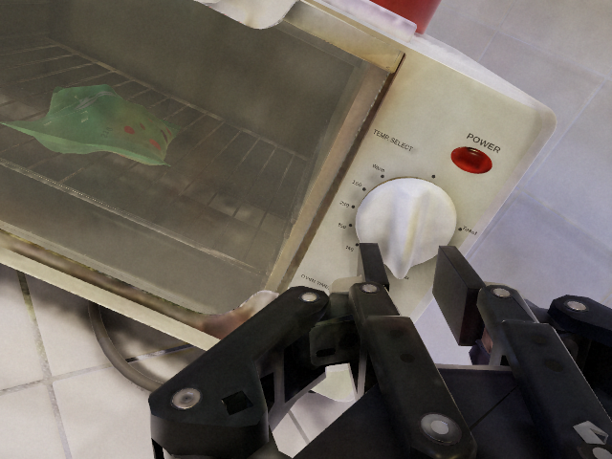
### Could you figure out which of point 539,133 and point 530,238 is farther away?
Point 530,238, it's more distant.

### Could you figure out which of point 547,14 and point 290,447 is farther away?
Point 547,14, it's more distant.

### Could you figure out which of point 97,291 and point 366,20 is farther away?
Point 97,291, it's more distant.

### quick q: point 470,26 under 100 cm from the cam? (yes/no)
yes

